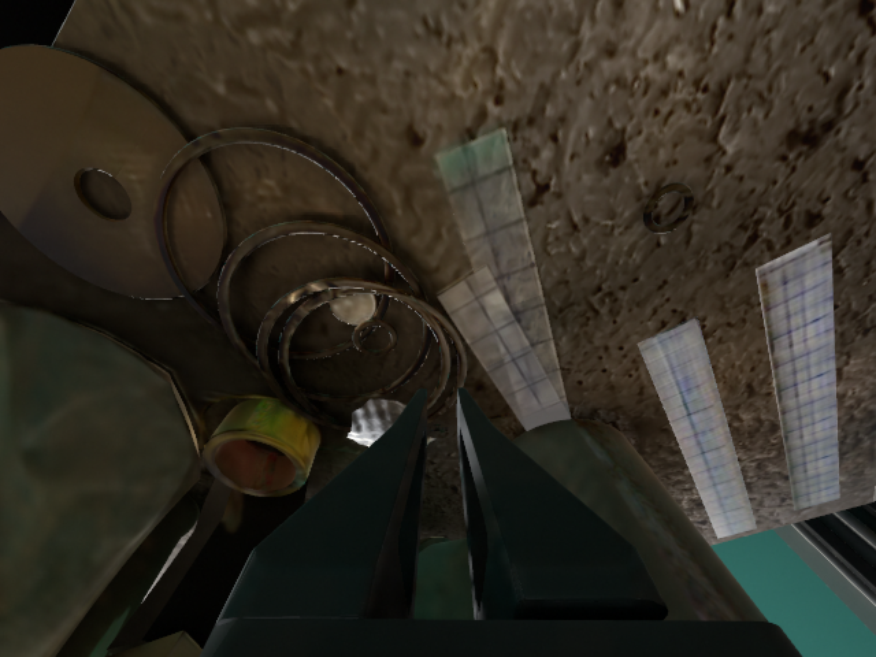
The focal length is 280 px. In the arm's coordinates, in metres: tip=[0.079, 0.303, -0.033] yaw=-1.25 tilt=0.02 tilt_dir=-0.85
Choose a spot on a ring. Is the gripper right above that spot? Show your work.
Ring: pixel (355, 281)
Going straight down, the gripper lands at: (440, 354)
Offset right in the image ~ -0.035 m
Offset up in the image ~ 0.043 m
Image right, in the arm's axes = (cos(yaw), sin(yaw)) = (cos(-1.25), sin(-1.25)) = (0.315, -0.949)
Image up, in the arm's axes = (-sin(yaw), cos(yaw)) = (0.949, 0.315)
Move = offset right * image right + offset up * image up = -0.035 * (0.315, -0.949) + 0.043 * (0.949, 0.315) = (0.030, 0.047) m
Goal = tip + move = (0.079, 0.303) + (0.030, 0.047) = (0.109, 0.350) m
Distance to move = sqrt(0.030**2 + 0.047**2) = 0.056 m
Lined up (within 0.02 m)? 0.056 >= 0.02, so no
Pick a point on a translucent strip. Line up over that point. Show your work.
Translucent strip: pixel (472, 308)
Going straight down, the gripper lands at: (440, 354)
Offset right in the image ~ 0.015 m
Offset up in the image ~ 0.027 m
Image right, in the arm's axes = (cos(yaw), sin(yaw)) = (cos(-1.25), sin(-1.25)) = (0.315, -0.949)
Image up, in the arm's axes = (-sin(yaw), cos(yaw)) = (0.949, 0.315)
Move = offset right * image right + offset up * image up = 0.015 * (0.315, -0.949) + 0.027 * (0.949, 0.315) = (0.030, -0.006) m
Goal = tip + move = (0.079, 0.303) + (0.030, -0.006) = (0.109, 0.297) m
Distance to move = sqrt(0.030**2 + (-0.006)**2) = 0.031 m
Lined up before moving (within 0.02 m)? 0.031 >= 0.02, so no
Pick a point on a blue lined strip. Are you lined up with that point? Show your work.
Blue lined strip: pixel (801, 386)
Going straight down, the gripper lands at: (440, 354)
Offset right in the image ~ 0.197 m
Offset up in the image ~ -0.022 m
Image right, in the arm's axes = (cos(yaw), sin(yaw)) = (cos(-1.25), sin(-1.25)) = (0.315, -0.949)
Image up, in the arm's axes = (-sin(yaw), cos(yaw)) = (0.949, 0.315)
Move = offset right * image right + offset up * image up = 0.197 * (0.315, -0.949) + (-0.022) * (0.949, 0.315) = (0.041, -0.194) m
Goal = tip + move = (0.079, 0.303) + (0.041, -0.194) = (0.120, 0.109) m
Distance to move = sqrt(0.041**2 + (-0.194)**2) = 0.198 m
Lined up (within 0.02 m)? 0.198 >= 0.02, so no
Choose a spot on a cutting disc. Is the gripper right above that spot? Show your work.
Cutting disc: pixel (108, 133)
Going straight down, the gripper lands at: (440, 354)
Offset right in the image ~ -0.115 m
Offset up in the image ~ 0.095 m
Image right, in the arm's axes = (cos(yaw), sin(yaw)) = (cos(-1.25), sin(-1.25)) = (0.315, -0.949)
Image up, in the arm's axes = (-sin(yaw), cos(yaw)) = (0.949, 0.315)
Move = offset right * image right + offset up * image up = -0.115 * (0.315, -0.949) + 0.095 * (0.949, 0.315) = (0.054, 0.139) m
Goal = tip + move = (0.079, 0.303) + (0.054, 0.139) = (0.133, 0.442) m
Distance to move = sqrt(0.054**2 + 0.139**2) = 0.149 m
Lined up (within 0.02 m)? 0.149 >= 0.02, so no
